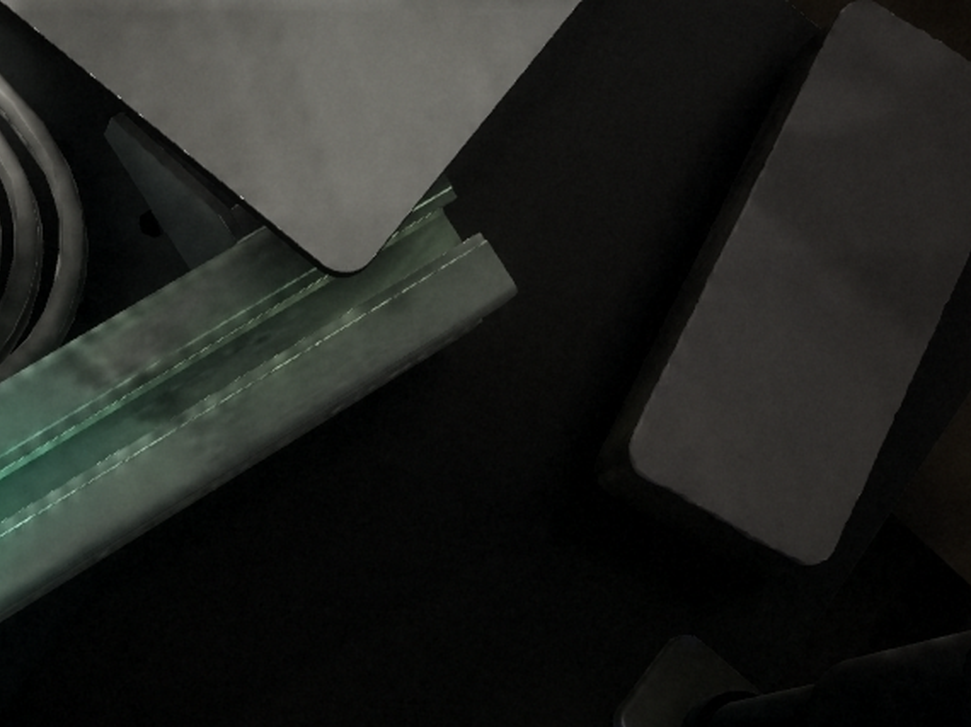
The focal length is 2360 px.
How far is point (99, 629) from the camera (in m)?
0.51
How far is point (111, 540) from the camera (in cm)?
47.0
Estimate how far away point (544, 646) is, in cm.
53.6
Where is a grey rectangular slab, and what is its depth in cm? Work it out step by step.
Location: (919, 169)
Opposite edges: (695, 543), (943, 42)
Apparent span = √((943 - 695)² + (543 - 42)²) = 559 px
Real span ≈ 13.3 cm
Depth = focal length × real span / apparent span = 2360 × 13.3 / 559 = 56.2 cm
